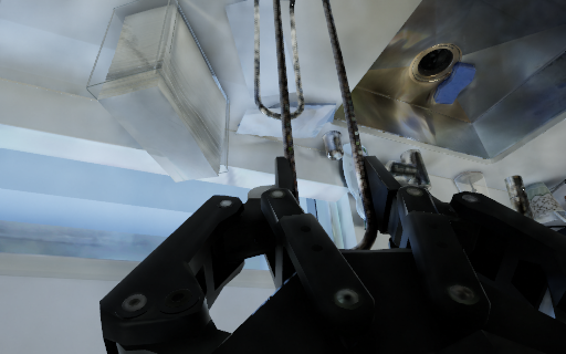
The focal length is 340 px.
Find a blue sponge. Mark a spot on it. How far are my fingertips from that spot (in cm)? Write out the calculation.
Where the fingertips would meet: pixel (323, 174), depth ≈ 17.3 cm
Blue sponge: pixel (461, 70), depth ≈ 89.2 cm
Ahead = object depth - fingertip depth = 89.2 - 17.3 = 71.9 cm
Right of the fingertips ≈ 44.4 cm
Down from the fingertips ≈ -27.6 cm
Straight-line distance = √(ahead² + right² + down²) = √(71.9² + 44.4² + (-27.6)²) = 88.9 cm
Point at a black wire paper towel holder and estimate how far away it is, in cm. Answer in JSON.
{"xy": [290, 153], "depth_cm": 16.4}
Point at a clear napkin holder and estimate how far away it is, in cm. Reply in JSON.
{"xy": [129, 39], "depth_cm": 48.1}
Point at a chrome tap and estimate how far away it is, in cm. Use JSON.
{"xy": [416, 165], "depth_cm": 88.5}
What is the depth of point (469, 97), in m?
1.003
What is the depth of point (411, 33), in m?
0.812
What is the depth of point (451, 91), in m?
0.950
